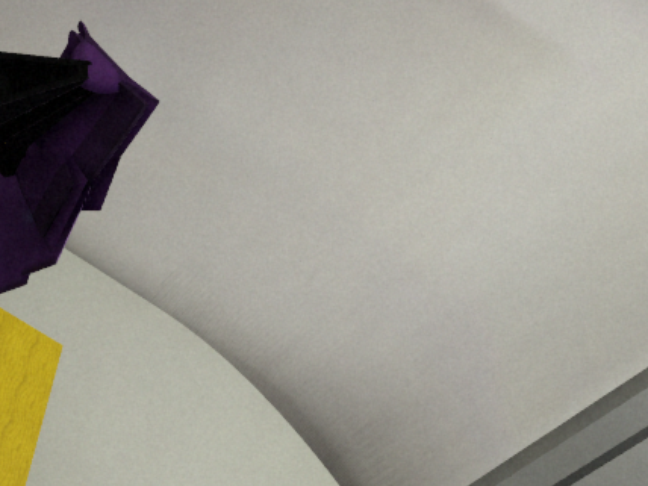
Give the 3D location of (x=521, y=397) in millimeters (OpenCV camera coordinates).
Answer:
(272, 213, 1723)

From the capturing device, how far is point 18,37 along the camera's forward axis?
60.81 inches

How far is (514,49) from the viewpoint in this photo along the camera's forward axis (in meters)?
1.544

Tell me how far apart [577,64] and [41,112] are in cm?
88.0

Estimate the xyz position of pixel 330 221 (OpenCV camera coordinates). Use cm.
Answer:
(0.9, -2.9, 171.3)

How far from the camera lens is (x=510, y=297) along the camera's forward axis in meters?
1.718

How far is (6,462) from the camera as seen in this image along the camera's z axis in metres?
1.294

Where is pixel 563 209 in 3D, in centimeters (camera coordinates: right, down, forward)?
(31.5, -4.3, 165.4)

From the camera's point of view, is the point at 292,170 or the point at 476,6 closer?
the point at 476,6

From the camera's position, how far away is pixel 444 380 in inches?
70.41

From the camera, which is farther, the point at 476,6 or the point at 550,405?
the point at 550,405

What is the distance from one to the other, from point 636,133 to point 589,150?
61mm

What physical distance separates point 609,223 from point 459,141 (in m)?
0.222

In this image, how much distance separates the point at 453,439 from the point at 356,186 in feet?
1.309

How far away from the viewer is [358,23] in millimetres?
1526

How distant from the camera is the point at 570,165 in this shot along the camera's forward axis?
1.627m

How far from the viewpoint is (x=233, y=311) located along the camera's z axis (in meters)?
1.818

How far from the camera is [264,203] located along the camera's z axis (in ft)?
5.567

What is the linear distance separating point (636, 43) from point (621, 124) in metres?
0.109

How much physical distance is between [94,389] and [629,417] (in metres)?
0.699

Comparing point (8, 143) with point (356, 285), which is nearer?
point (8, 143)

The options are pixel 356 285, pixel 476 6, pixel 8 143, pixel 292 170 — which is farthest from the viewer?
pixel 356 285

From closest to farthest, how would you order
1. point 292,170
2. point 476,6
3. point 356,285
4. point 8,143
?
1. point 8,143
2. point 476,6
3. point 292,170
4. point 356,285
